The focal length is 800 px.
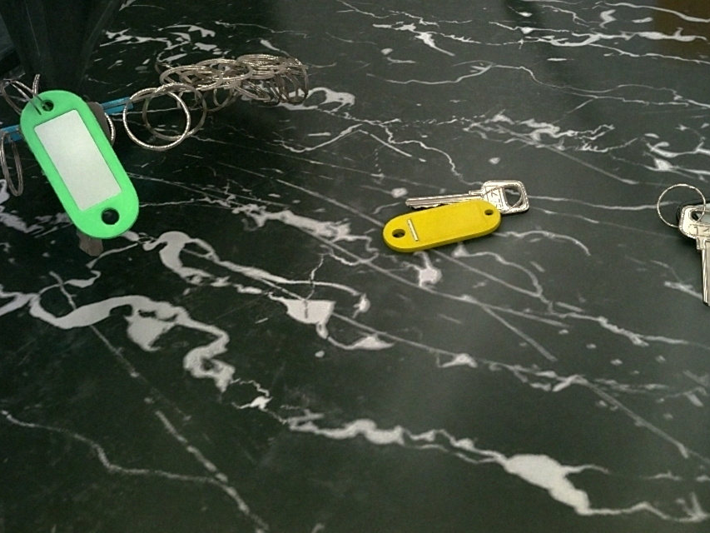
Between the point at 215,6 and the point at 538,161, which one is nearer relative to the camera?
the point at 538,161

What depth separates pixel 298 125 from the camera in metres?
0.409

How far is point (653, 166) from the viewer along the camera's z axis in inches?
14.01

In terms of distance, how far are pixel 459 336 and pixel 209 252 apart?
11.5 cm

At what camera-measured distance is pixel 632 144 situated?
1.214 feet

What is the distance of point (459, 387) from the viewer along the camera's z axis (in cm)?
27.2

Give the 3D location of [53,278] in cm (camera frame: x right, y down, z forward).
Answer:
(-12.4, 0.5, 33.5)

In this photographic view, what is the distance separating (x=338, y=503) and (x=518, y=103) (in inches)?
9.47

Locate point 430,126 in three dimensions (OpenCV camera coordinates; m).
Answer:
(0.038, -0.070, 0.397)

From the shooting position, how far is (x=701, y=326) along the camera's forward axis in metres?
0.283

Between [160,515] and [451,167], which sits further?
[451,167]

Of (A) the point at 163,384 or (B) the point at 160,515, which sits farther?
(A) the point at 163,384

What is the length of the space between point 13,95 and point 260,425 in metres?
0.292

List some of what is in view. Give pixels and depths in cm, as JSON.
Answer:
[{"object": "ring-edged oval disc", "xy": [284, 67], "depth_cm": 34.2}]

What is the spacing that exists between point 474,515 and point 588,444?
44mm

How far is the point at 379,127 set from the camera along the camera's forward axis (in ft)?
1.315

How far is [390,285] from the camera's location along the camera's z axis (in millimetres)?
314

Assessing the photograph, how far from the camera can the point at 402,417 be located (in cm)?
26.5
